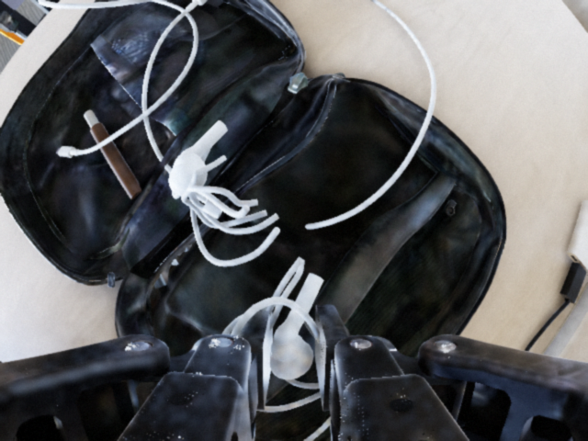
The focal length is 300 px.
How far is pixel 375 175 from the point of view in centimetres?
15.5

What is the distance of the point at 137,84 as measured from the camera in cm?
15.2

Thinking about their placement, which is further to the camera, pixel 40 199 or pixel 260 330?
pixel 40 199

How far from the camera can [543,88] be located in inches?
6.95

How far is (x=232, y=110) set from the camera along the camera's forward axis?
0.525 feet

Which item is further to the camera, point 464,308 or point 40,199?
point 40,199

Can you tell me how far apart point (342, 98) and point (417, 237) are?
9.0 cm

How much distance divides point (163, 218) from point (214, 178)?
3.8 centimetres

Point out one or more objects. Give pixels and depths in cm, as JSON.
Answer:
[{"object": "white charging cable", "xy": [65, 152], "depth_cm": 15.7}, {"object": "black cable", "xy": [573, 273], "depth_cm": 16.9}, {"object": "white tangled strands", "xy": [181, 174], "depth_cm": 9.4}, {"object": "slim brown stick", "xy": [111, 149], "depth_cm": 15.9}]

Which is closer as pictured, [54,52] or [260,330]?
[260,330]

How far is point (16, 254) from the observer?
172mm

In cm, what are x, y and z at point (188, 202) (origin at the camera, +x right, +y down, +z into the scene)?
(-3.7, -0.6, 10.0)

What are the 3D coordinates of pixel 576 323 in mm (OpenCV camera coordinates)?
(242, 89, 163)

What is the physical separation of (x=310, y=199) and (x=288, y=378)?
0.092 meters

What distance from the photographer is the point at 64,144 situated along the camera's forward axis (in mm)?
168

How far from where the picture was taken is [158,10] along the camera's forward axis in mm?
166

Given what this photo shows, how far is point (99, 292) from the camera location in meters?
0.173

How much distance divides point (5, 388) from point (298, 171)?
0.474ft
